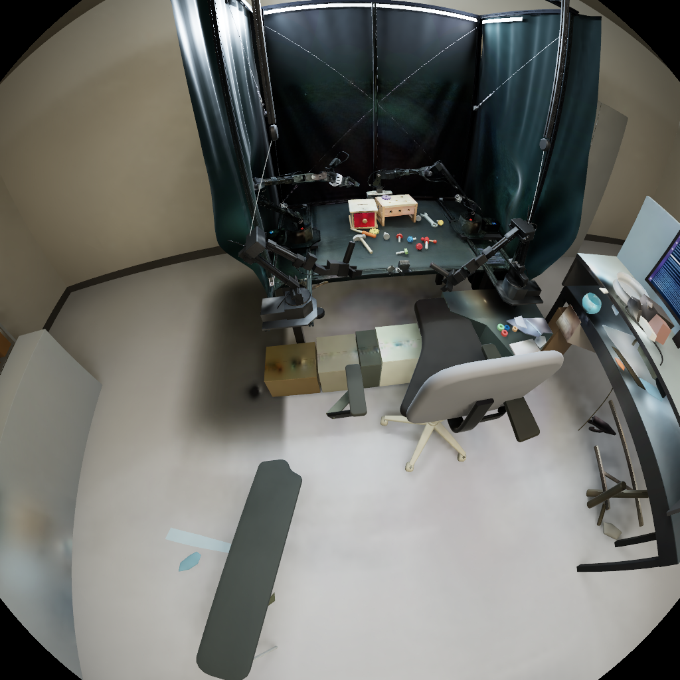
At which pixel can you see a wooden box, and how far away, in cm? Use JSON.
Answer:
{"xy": [359, 219], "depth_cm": 148.3}

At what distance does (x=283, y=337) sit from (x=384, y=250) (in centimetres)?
101.4

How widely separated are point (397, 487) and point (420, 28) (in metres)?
2.474

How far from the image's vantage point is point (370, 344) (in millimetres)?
1672

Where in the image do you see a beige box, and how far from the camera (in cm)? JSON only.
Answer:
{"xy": [328, 350], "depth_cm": 168.6}

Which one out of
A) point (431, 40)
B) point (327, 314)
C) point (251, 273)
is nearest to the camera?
point (431, 40)

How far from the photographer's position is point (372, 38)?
3.033 feet

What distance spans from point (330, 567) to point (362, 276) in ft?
4.708

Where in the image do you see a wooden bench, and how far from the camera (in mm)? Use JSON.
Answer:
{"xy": [382, 206], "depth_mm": 1444}

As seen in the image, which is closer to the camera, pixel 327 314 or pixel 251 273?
pixel 327 314

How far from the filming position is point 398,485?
1.417 meters

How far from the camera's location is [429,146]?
57.69 inches

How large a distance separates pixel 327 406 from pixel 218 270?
5.830 ft

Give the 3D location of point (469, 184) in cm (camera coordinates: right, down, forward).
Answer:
(83.6, -99.9, 158.7)

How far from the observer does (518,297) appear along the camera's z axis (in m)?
1.113

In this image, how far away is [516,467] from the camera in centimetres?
139.3

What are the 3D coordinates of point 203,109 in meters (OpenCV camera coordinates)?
(-0.371, -0.628, 0.566)

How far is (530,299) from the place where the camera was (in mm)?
1126

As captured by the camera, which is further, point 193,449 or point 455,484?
point 193,449

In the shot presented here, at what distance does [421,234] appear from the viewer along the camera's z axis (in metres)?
1.487
